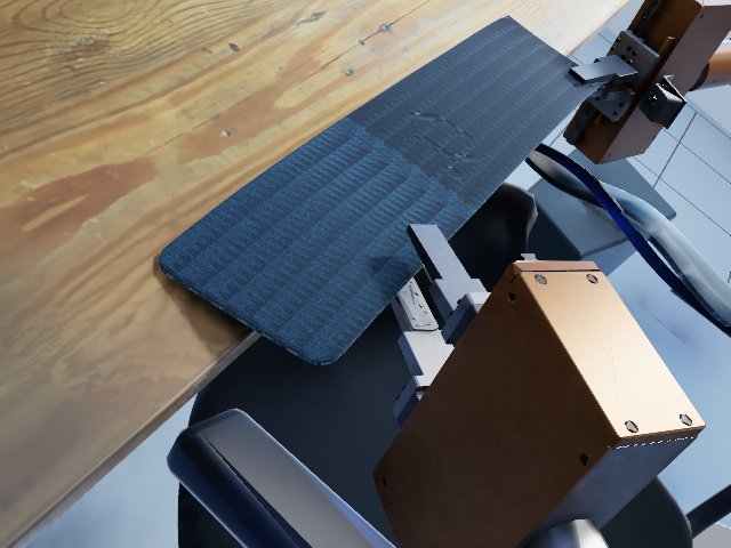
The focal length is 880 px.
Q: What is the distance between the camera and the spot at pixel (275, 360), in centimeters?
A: 74.2 centimeters
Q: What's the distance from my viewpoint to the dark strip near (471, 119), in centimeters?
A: 56.7 centimeters
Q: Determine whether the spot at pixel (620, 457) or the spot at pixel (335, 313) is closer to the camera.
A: the spot at pixel (620, 457)
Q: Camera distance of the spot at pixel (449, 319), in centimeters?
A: 38.4 centimeters
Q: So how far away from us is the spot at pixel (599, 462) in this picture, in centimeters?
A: 30.3 centimeters
